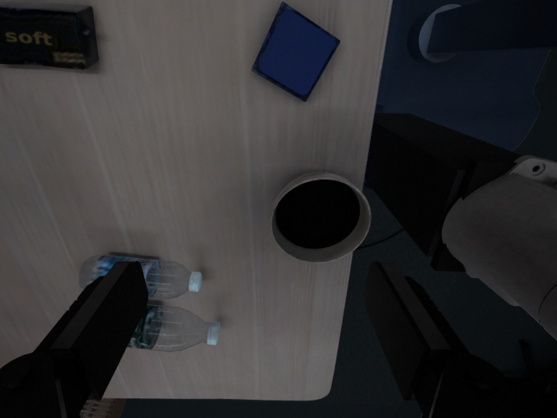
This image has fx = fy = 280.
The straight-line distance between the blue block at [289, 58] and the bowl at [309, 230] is 8 inches.
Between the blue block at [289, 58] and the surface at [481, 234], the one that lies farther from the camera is the surface at [481, 234].
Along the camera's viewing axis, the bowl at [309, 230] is 14 inches out.
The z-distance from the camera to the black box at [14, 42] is 10 inches.
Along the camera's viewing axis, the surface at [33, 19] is 10 inches out.
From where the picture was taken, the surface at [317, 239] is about 14 inches away.
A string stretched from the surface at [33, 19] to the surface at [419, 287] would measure 15 inches.
